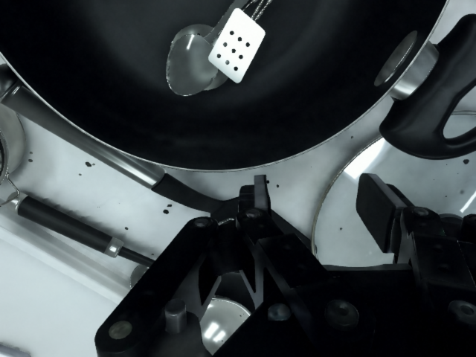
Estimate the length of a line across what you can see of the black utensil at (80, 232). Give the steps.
Actual size ≈ 1.8 cm
Endpoints: (76, 240), (85, 223)
Apparent size = √((85 − 76)² + (240 − 223)²) = 19 px
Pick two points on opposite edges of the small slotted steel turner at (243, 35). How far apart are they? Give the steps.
Actual size ≈ 3.0 cm
Endpoints: (224, 25), (260, 45)
Apparent size = √((260 − 224)² + (45 − 25)²) = 41 px
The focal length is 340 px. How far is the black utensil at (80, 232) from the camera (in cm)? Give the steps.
Depth = focal length × actual size ÷ apparent size = 340 × 1.8 ÷ 19 = 32.2 cm
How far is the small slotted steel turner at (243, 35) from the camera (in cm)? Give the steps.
Depth = focal length × actual size ÷ apparent size = 340 × 3.0 ÷ 41 = 24.9 cm
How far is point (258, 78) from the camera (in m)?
0.281
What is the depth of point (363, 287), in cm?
9.0
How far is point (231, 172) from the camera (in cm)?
32.1
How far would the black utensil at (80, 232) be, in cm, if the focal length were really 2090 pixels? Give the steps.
Depth = focal length × actual size ÷ apparent size = 2090 × 1.8 ÷ 19 = 198.0 cm
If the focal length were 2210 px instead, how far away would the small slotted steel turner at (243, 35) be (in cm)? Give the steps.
Depth = focal length × actual size ÷ apparent size = 2210 × 3.0 ÷ 41 = 161.7 cm
